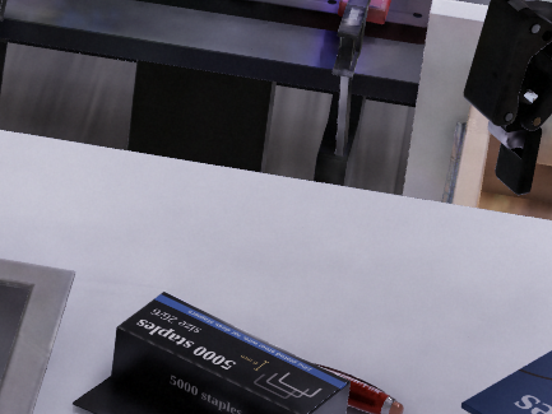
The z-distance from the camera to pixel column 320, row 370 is 2.33 m.
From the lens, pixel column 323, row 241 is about 2.49 m away.
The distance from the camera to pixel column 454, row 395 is 2.39 m.
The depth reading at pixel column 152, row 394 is 2.35 m.
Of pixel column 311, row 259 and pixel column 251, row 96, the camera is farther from pixel column 251, row 96.
